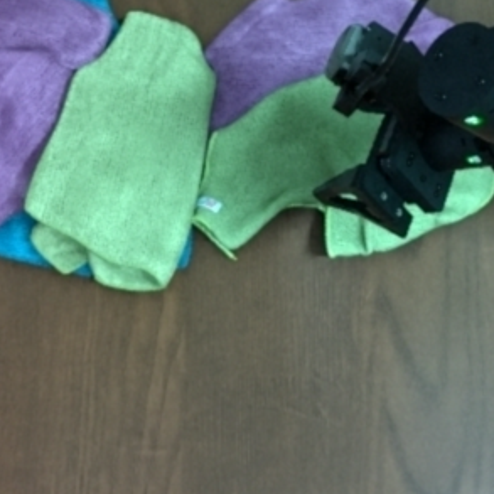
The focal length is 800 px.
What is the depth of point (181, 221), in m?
0.727
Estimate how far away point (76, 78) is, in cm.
74.2
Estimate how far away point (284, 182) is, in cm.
75.6
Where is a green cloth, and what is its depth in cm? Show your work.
Pixel: (132, 140)
Edge pixels: (91, 269), (165, 18)
Size in the image = sqrt((165 - 91)**2 + (269 - 18)**2) = 262 px
True size ~ 25.7 cm
Distance = focal length * true size / size in the image = 800 * 25.7 / 262 = 78.5 cm
